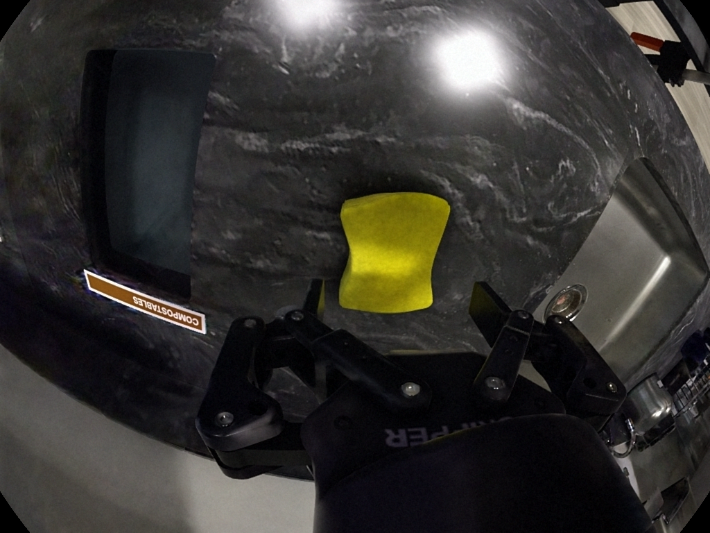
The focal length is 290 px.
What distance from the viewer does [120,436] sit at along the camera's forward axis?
10.04 inches

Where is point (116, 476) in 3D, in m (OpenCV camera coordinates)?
(-0.307, 0.270, 0.209)

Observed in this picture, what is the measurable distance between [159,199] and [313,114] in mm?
370

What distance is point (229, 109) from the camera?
0.17 m

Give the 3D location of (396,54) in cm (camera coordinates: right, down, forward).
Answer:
(2.7, -13.8, 15.3)

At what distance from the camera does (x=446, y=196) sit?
210mm

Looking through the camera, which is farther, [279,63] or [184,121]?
[184,121]

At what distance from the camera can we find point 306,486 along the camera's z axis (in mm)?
316

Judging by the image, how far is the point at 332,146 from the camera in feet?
0.62

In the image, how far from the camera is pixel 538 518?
0.072ft

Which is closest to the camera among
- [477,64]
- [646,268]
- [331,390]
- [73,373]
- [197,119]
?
[331,390]

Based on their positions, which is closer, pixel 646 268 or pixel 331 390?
pixel 331 390

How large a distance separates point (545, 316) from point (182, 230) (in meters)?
0.71

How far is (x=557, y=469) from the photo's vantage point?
28 millimetres

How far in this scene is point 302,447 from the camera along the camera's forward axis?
0.07 meters

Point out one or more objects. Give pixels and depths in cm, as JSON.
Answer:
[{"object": "sink strainer", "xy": [558, 305], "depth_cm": 50.3}, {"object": "silver container", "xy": [645, 400], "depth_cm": 42.0}, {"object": "yellow sponge", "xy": [398, 230], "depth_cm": 19.6}]

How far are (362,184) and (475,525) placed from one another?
0.20 m

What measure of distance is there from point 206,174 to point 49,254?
11.72 inches
